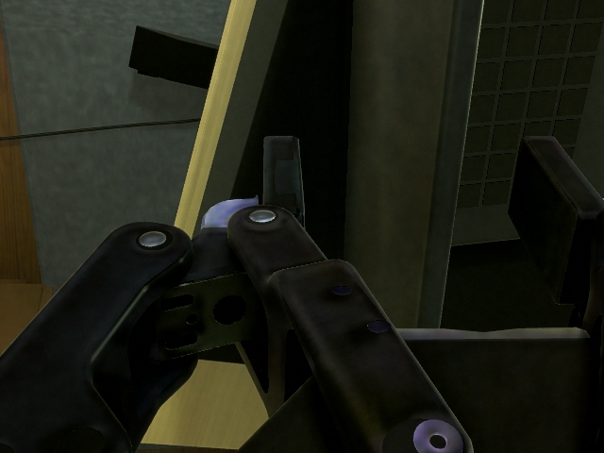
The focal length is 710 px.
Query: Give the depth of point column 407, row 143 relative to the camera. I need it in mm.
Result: 181 millimeters
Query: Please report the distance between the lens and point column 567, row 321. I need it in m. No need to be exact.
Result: 0.52 meters
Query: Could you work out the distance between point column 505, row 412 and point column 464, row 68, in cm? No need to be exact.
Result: 7 centimeters
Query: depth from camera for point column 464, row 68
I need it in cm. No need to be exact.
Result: 13 centimeters
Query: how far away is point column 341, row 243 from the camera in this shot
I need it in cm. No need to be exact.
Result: 45 centimeters
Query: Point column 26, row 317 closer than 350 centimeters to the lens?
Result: yes
